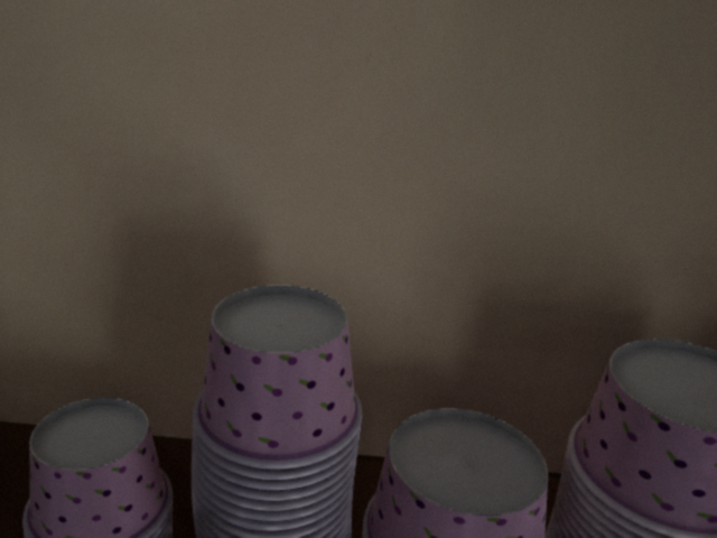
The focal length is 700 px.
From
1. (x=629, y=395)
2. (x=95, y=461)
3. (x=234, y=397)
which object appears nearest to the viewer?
(x=234, y=397)

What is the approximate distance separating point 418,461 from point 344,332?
4.14 inches

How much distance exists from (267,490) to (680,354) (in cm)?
26.7

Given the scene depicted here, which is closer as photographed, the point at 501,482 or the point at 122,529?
the point at 501,482

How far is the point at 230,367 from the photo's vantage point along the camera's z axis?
0.36 metres

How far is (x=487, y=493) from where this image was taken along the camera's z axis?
1.325ft

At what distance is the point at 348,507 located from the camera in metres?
0.42

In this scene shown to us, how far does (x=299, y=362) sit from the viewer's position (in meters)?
0.35

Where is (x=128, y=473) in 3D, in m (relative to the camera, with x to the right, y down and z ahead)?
(-0.145, 0.129, 0.442)

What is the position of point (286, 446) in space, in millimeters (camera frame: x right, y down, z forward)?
(-38, 93, 366)

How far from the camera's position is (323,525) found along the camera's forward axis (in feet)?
1.29

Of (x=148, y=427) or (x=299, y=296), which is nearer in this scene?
(x=299, y=296)

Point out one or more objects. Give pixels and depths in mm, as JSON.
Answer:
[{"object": "paper cup", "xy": [260, 385], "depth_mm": 354}]

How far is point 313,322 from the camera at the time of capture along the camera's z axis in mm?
389

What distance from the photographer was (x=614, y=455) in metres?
0.40

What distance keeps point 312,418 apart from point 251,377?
40 mm

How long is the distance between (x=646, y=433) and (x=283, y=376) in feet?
0.65

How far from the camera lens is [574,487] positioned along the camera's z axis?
42.5 centimetres
